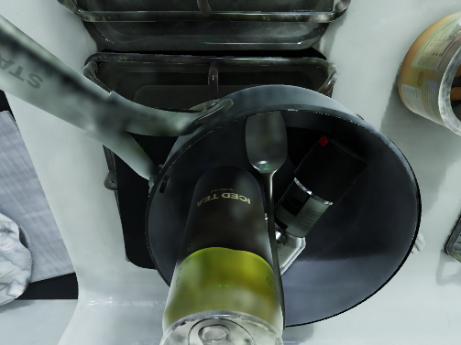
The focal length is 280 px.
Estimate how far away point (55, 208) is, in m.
0.305
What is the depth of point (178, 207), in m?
0.240
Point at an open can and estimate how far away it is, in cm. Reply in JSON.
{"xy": [419, 83], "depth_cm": 21.9}
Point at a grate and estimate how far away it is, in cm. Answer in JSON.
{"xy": [67, 3], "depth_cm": 20.3}
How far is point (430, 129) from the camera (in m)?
0.276
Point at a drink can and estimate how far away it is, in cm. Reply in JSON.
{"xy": [232, 274], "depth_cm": 12.3}
